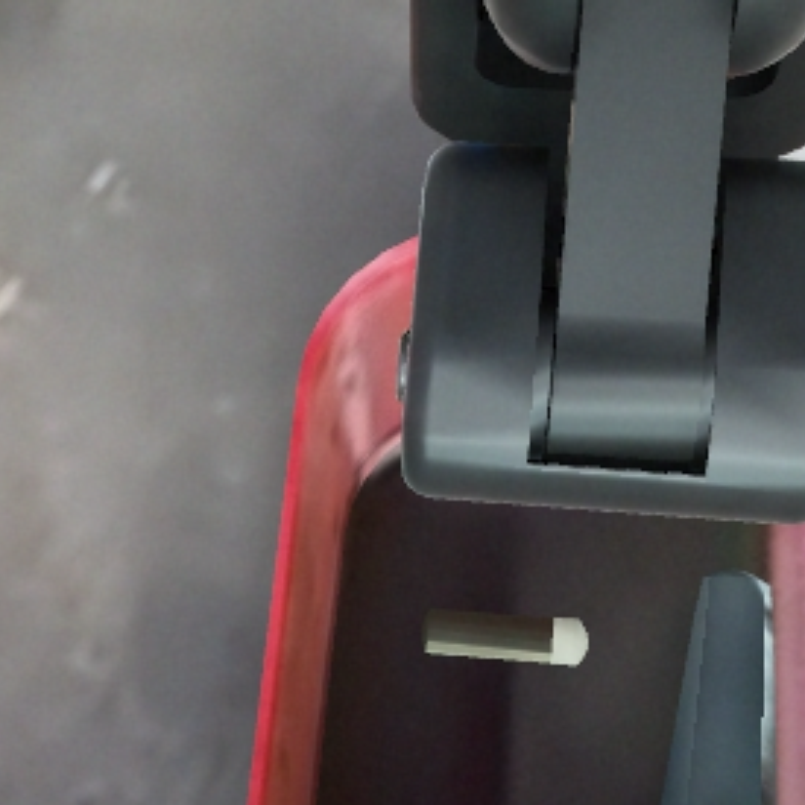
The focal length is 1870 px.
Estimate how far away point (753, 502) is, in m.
0.12
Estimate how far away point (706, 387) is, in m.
0.12
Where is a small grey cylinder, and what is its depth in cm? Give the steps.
Pixel: (472, 639)
Opposite edges: (421, 631), (588, 642)
Size in the image = √((588 − 421)² + (642 − 631)²) = 167 px
Real size ≈ 3.0 cm
Distance = focal length × real size ÷ size in the image = 1870 × 3.0 ÷ 167 = 33.6 cm
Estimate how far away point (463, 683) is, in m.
0.34
